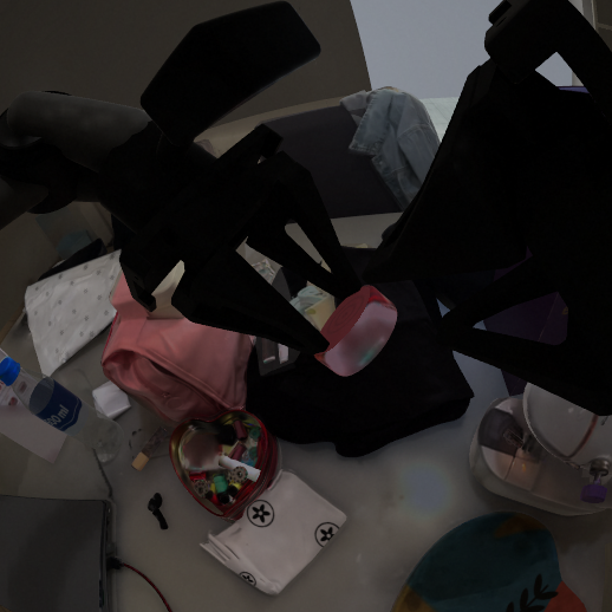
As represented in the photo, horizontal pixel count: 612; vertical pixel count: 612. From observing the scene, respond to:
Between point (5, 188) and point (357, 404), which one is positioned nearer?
point (5, 188)

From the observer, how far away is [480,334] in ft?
0.343

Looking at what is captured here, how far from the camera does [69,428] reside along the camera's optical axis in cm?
31.4

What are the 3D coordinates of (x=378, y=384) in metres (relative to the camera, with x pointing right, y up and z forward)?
(0.074, -0.080, 0.318)

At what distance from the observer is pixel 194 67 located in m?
0.058

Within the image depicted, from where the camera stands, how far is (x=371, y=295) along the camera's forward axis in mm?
150

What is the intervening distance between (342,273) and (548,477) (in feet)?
0.878

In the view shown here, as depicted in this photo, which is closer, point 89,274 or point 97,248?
point 89,274

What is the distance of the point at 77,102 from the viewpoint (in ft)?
0.334

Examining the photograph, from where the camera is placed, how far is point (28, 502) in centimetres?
30.6

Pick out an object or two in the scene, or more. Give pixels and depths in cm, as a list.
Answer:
- water bottle (34, 385): 27.4 cm
- red heart tin (230, 417): 36.3 cm
- grey laptop (63, 570): 23.1 cm
- pink round case (353, 331): 14.2 cm
- folded white printed cloth (259, 542): 27.0 cm

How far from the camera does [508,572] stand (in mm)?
192

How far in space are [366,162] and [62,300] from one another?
83.4cm

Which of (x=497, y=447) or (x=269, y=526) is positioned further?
(x=269, y=526)

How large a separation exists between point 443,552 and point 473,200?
0.335m

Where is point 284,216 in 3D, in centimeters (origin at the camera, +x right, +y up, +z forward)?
(-1.1, 4.4, 15.6)

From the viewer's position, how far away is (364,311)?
0.145 metres

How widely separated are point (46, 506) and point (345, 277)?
20.77 inches
